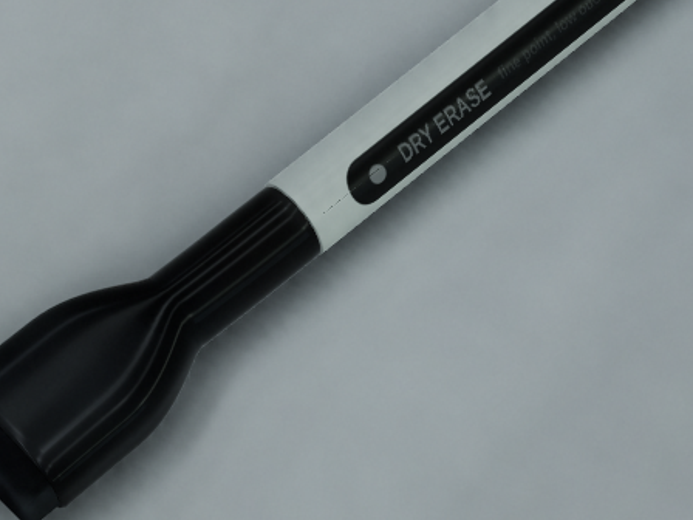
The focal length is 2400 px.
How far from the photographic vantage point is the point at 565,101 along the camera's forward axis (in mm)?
297

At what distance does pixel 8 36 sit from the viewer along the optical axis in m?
0.307

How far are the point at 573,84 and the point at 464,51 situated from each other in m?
0.017

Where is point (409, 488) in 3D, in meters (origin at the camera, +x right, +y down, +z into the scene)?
(0.007, 0.026, 0.272)

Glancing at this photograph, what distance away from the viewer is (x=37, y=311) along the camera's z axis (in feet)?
0.939

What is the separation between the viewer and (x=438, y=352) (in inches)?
11.03

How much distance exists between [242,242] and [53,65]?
4.4 cm

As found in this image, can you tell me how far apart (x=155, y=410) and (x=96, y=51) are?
5.7cm

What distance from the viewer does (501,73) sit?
0.288 metres

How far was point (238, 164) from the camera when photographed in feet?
0.968

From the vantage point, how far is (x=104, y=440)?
267 mm

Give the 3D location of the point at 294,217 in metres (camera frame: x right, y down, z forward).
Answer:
(-0.006, -0.005, 0.278)

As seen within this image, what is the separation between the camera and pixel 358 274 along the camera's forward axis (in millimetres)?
286

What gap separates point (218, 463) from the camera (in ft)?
0.901

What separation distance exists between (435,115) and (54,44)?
2.10 inches

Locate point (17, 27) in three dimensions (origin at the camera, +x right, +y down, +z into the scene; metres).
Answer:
(-0.042, -0.030, 0.308)

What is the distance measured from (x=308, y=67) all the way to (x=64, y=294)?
4.3cm
